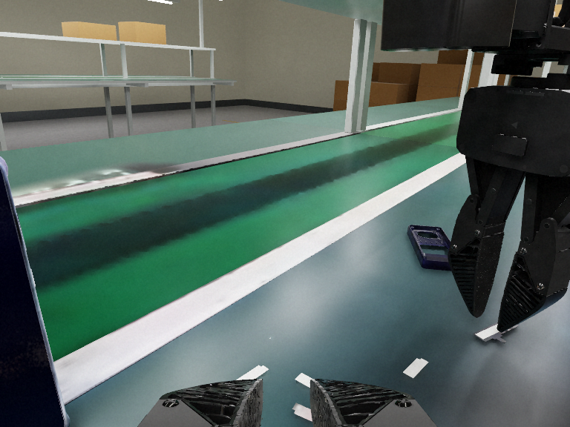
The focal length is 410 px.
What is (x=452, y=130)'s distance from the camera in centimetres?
148.0

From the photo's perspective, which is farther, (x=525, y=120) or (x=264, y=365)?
(x=264, y=365)

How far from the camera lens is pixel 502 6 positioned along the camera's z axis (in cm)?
17.8

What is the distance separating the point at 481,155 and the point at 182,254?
1.016 feet

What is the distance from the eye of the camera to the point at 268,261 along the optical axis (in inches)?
16.89

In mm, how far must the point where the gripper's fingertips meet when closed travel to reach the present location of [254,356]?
126

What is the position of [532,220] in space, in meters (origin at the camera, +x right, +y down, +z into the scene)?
(0.159, 0.005, 0.263)

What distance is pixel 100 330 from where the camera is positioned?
31.7 cm

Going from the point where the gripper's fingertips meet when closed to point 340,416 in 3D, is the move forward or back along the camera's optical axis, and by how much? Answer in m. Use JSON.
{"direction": "back", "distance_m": 0.060}

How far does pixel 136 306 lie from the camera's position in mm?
349

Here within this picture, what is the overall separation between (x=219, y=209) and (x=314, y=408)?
456 millimetres

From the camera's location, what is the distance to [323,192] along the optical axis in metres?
0.69

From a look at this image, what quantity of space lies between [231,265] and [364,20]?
1.03m

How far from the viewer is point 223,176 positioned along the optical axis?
76.1cm

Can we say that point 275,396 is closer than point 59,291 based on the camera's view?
Yes

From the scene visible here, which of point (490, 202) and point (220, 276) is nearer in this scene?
point (490, 202)

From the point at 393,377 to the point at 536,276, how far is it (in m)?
0.12

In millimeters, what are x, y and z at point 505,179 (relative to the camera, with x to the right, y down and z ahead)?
(149, -23, 276)

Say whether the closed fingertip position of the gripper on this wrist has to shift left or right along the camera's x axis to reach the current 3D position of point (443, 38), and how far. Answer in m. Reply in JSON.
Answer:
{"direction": "right", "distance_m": 0.066}

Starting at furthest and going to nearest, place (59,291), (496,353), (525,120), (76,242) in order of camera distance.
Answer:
1. (76,242)
2. (59,291)
3. (496,353)
4. (525,120)

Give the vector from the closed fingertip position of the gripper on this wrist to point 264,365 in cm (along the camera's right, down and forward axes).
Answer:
(-1.5, 3.1, 11.3)

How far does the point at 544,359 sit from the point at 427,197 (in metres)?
0.40

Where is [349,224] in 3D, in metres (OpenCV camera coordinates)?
(0.086, 0.015, 0.538)

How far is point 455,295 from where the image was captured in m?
0.38

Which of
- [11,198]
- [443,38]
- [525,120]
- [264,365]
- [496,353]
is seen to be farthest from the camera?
[496,353]

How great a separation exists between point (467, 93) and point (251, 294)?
0.773 ft

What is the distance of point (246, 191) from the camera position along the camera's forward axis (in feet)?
2.21
